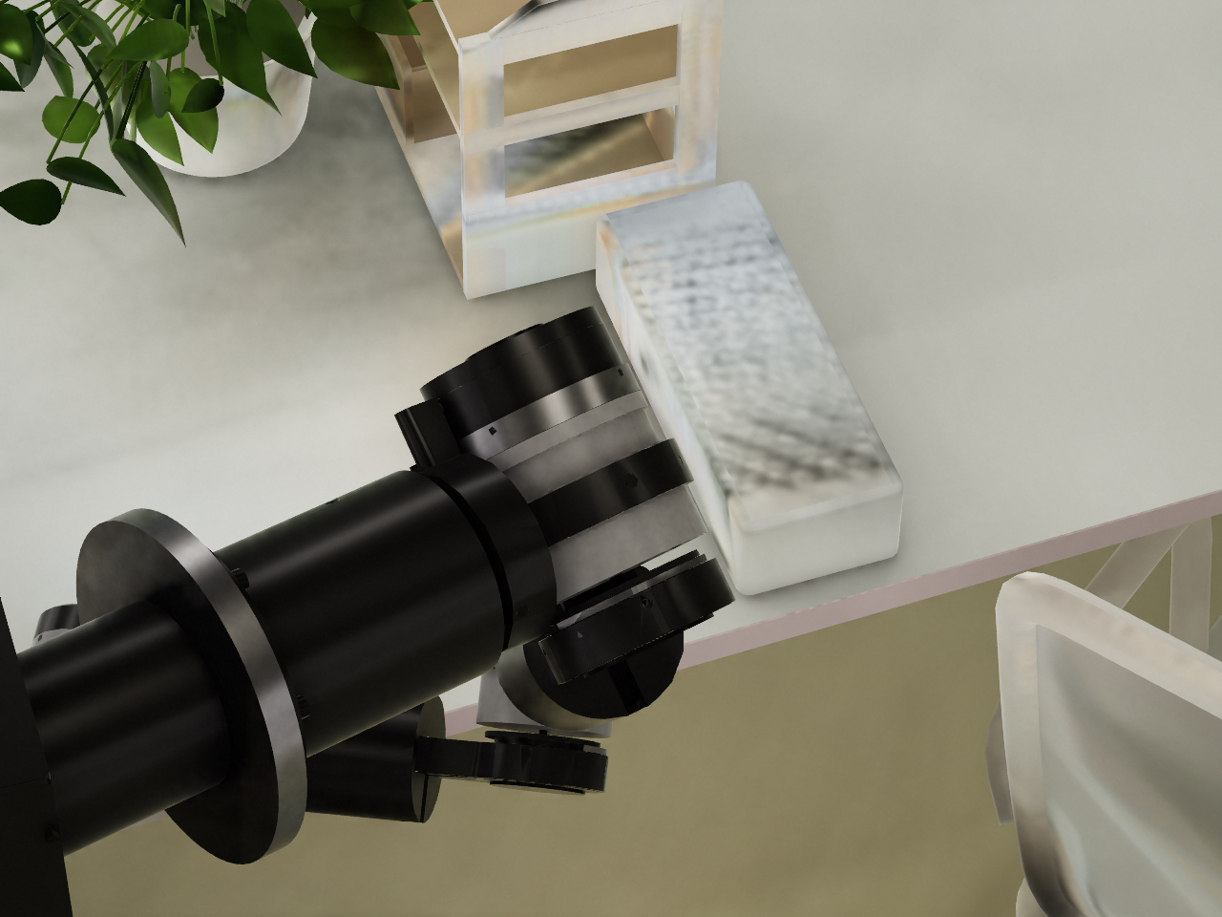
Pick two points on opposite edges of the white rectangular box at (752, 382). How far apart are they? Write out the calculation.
Actual span ≈ 12.5 cm
Endpoints: (660, 426), (833, 345)
Span in pixels = √((833 - 660)² + (426 - 345)²) = 191 px
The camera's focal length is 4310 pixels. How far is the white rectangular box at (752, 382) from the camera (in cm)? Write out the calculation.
Distance = focal length × actual span / span in pixels = 4310 × 12.5 / 191 = 282.1 cm
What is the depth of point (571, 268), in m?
2.902
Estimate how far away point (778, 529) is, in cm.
268.5
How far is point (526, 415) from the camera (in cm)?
199.7
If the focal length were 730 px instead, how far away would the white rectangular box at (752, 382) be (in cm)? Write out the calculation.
Distance = focal length × actual span / span in pixels = 730 × 12.5 / 191 = 47.8 cm
